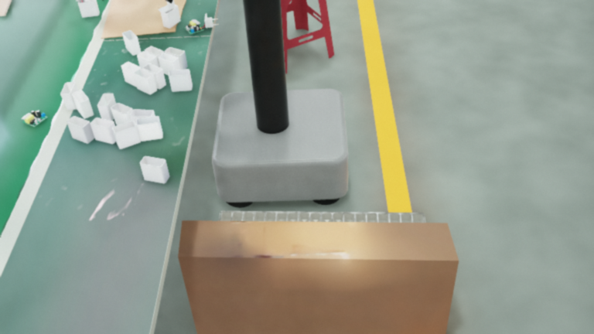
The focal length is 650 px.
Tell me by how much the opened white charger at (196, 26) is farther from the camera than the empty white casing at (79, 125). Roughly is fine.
Approx. 38 centimeters.
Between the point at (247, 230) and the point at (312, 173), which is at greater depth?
The point at (312, 173).
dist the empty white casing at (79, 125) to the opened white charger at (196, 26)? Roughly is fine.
Approx. 57 centimeters.
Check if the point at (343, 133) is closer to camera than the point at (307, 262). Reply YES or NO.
NO.
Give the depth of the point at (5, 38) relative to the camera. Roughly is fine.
Approx. 219 centimeters.
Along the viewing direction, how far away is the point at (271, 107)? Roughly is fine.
Approx. 246 centimeters.
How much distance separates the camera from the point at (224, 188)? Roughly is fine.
Approx. 251 centimeters.
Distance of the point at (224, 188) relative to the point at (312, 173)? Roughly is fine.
Approx. 35 centimeters.
